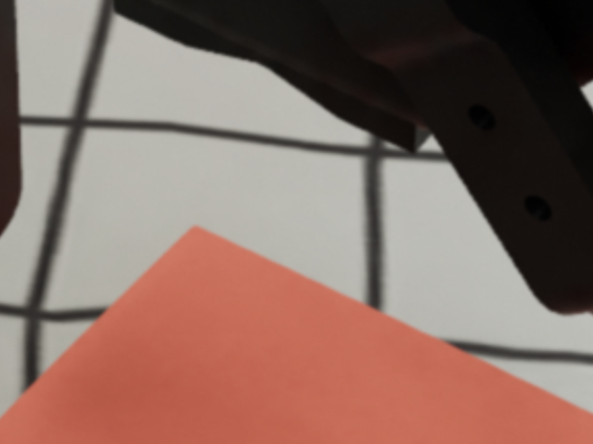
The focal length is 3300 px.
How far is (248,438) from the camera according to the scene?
1.167 feet

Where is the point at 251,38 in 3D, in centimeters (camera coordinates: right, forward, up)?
(-0.4, 28.1, 1.6)

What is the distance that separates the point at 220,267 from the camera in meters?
0.373

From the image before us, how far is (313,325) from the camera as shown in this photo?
368 millimetres

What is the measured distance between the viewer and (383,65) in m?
0.263

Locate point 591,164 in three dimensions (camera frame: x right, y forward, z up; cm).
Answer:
(2.3, 26.0, 0.5)

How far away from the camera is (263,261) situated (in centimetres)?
37.4

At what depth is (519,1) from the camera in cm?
25.7

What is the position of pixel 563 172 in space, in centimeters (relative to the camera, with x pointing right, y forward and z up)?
(2.1, 26.0, 0.4)

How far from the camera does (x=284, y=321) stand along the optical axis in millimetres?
368

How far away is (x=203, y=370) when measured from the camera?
1.188 ft

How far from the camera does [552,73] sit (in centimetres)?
25.9
